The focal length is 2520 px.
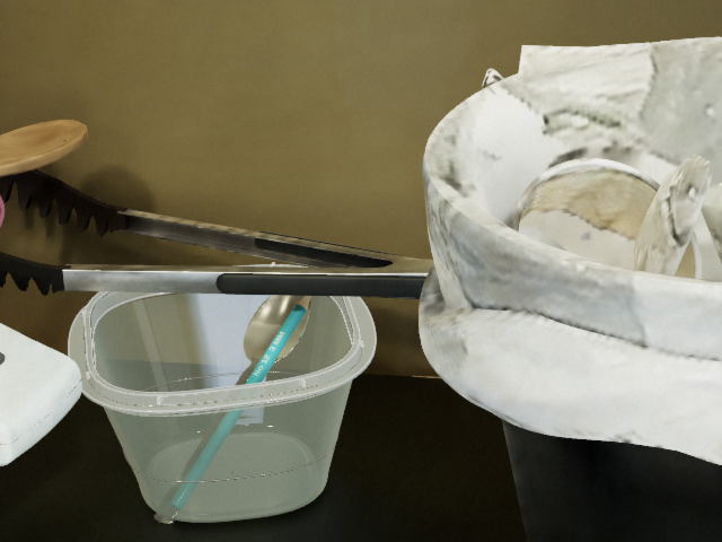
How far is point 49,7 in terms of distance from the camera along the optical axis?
146.9cm

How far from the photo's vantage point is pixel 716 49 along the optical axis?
3.924 ft

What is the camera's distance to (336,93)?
1.452 meters

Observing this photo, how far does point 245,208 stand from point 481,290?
480mm

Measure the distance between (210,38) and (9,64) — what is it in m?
0.127

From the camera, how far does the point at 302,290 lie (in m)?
1.385

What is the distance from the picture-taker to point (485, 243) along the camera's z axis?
1017 millimetres

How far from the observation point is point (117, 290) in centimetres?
140.4

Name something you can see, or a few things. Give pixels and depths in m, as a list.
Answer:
- wooden spoon (49, 145): 1.431 m
- teal rod (266, 361): 1.393 m

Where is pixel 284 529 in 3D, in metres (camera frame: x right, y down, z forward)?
(-0.041, 0.138, 1.350)

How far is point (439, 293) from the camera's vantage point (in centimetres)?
110.1

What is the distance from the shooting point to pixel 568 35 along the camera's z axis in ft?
4.611

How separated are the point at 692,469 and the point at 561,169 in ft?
0.525

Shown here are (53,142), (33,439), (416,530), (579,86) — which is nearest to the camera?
(33,439)

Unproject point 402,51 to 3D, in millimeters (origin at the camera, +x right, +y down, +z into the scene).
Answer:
(23, -125, 1432)

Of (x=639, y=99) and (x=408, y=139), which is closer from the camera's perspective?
(x=639, y=99)

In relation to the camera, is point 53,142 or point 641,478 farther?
point 53,142

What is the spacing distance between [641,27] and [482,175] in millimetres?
317
